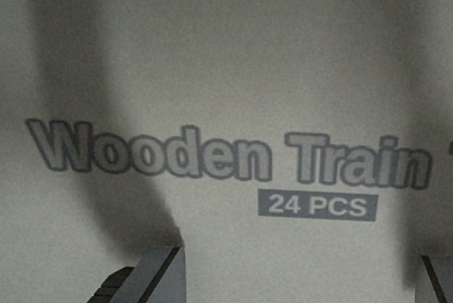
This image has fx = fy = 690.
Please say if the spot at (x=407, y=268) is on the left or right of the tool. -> Right, judging by the image.
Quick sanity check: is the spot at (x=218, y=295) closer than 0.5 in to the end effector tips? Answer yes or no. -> No
